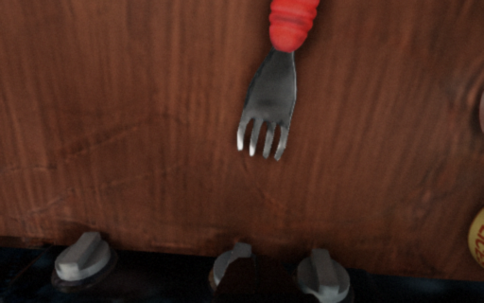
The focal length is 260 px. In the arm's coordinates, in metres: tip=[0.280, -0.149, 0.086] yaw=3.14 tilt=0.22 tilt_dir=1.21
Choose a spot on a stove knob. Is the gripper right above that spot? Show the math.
Stove knob: at (76, 261)
Going straight down, the gripper lands at: (255, 239)
Offset right in the image ≈ -0.099 m
Offset up in the image ≈ 0.003 m
Image right, in the arm's axes = (cos(yaw), sin(yaw)) = (cos(3.14), sin(3.14)) = (-1.000, 0.002)
Image up, in the arm's axes = (-sin(yaw), cos(yaw)) = (-0.002, -1.000)
Move = offset right × image right + offset up × image up = -0.099 × (-1.000, 0.002) + 0.003 × (-0.002, -1.000) = (0.099, -0.003) m
New position = tip + move = (0.280, -0.149) + (0.099, -0.003) = (0.379, -0.152) m
Distance to move = √(0.099² + (-0.003)²) = 0.099 m
Lined up (within 0.02 m)? 0.099 ≥ 0.02, so no
